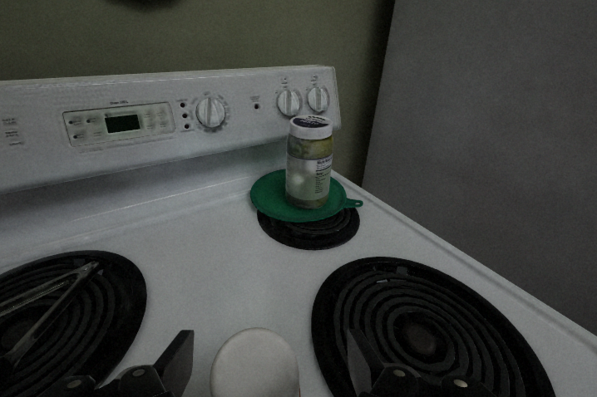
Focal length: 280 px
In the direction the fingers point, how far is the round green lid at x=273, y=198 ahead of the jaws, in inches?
15.3 inches.
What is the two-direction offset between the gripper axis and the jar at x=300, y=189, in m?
Go 0.044 metres right and 0.099 metres up.
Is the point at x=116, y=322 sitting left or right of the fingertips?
My answer: left.
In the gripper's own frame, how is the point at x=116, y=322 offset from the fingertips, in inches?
Go 7.9 inches left, 3.0 inches down and 8.4 inches forward.
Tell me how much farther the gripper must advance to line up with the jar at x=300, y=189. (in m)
0.328 metres.
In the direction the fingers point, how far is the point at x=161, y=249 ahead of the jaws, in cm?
28.9 centimetres or so.
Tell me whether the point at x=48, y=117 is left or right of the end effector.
Confirmed: left.
